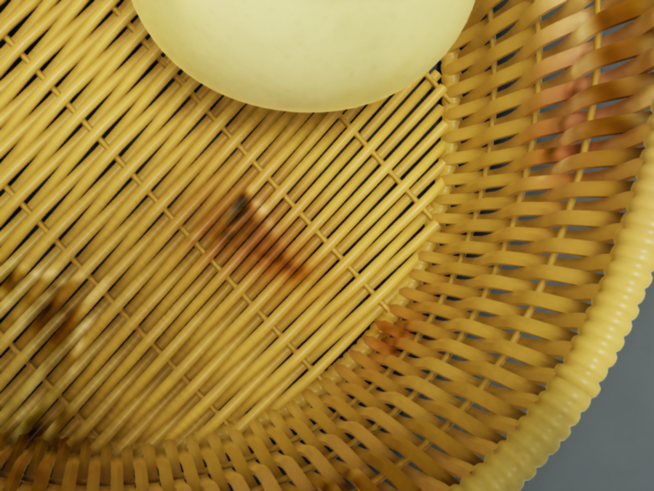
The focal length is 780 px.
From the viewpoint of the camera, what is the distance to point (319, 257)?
20.1cm

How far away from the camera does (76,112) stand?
0.195 meters

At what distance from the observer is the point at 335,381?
202 millimetres

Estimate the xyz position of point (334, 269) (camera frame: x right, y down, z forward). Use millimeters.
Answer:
(2, 6, 201)

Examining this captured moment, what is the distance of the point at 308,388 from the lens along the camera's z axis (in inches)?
7.94

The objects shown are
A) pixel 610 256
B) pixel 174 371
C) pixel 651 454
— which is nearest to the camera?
pixel 610 256

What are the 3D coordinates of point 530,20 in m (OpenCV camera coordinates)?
(0.045, -0.049, 0.172)

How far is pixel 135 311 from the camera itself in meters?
0.199

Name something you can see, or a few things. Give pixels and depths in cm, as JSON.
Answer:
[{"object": "wicker handbasket", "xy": [172, 433], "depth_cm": 19.6}]

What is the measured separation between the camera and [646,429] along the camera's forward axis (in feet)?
0.715

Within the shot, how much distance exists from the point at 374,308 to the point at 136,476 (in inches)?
2.83

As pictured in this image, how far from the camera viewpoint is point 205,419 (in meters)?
0.199

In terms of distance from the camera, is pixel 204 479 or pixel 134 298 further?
pixel 134 298

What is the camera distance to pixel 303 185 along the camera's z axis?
0.669 feet

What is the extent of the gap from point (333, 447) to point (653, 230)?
77mm

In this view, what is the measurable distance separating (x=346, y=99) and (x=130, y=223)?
2.83 inches

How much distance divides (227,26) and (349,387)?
0.091m

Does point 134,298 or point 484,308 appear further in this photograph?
point 134,298
